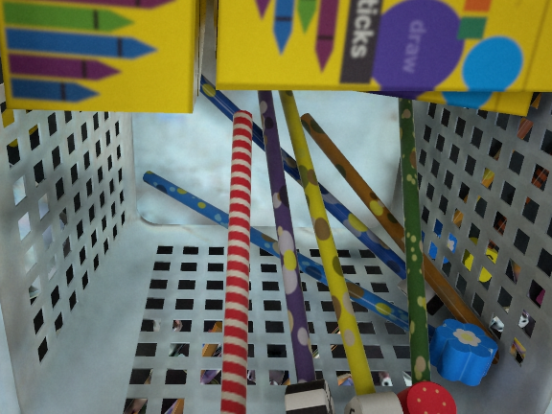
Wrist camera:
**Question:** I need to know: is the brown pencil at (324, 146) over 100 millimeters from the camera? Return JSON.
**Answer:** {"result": true}

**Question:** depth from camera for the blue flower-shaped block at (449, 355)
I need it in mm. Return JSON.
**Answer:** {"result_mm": 220}

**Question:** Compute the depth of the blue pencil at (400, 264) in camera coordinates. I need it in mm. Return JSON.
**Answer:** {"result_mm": 266}

